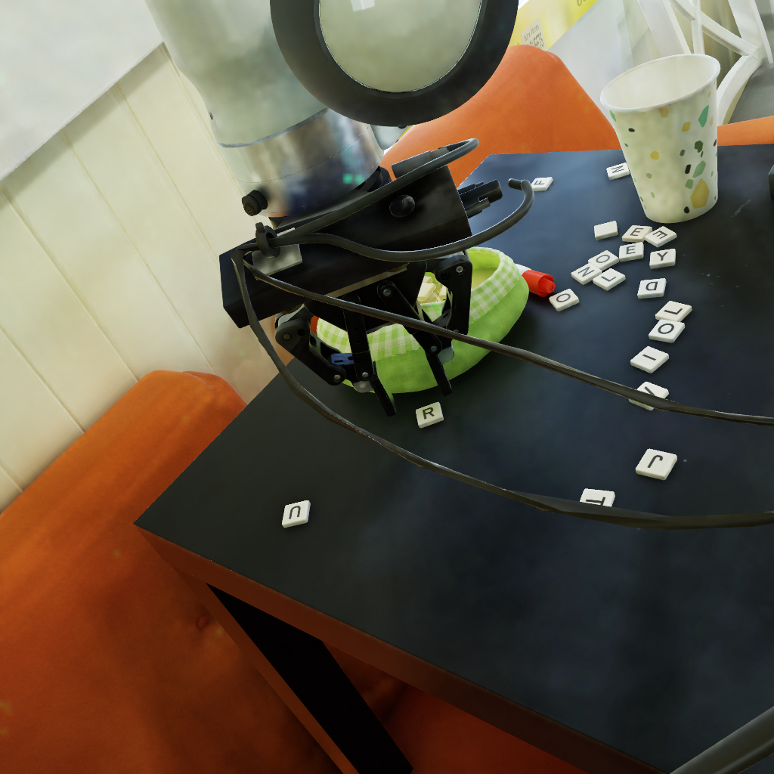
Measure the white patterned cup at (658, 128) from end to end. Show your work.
Physical size ~ 13.0 cm
Edge pixels: (657, 222), (660, 58)
Apparent size = sqrt((660 - 657)**2 + (222 - 58)**2) = 164 px
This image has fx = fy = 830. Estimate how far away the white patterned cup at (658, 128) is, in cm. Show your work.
Depth = focal length * physical size / apparent size = 830 * 13.0 / 164 = 65.8 cm
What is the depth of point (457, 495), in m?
0.544
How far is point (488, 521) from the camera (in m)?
0.517
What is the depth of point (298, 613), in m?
0.546
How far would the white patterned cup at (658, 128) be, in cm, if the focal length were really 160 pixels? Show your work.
Depth = focal length * physical size / apparent size = 160 * 13.0 / 164 = 12.7 cm
